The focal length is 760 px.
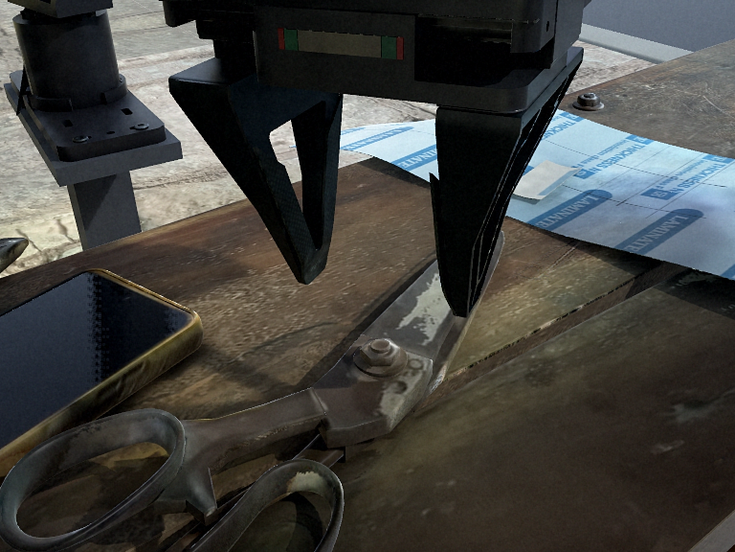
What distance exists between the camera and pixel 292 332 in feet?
1.047

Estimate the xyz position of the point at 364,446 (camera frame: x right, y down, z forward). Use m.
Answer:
(-0.001, 0.057, 0.257)

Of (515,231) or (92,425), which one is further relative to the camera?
(515,231)

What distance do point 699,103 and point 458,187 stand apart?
0.421m

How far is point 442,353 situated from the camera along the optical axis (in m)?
0.295

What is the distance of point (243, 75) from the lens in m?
0.207

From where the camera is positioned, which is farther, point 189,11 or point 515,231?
point 515,231

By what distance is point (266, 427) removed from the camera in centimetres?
23.9

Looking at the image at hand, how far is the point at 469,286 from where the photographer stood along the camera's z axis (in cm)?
22.2

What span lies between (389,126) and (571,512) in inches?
14.16

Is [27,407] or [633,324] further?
[633,324]

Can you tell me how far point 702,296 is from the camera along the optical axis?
0.334m

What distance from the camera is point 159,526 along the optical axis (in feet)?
0.764

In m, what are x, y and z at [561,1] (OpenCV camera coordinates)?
(0.044, -0.063, 0.175)

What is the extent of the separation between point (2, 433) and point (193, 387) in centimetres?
6.8

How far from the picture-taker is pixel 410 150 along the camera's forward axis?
46.9 cm

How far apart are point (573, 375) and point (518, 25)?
0.163 metres
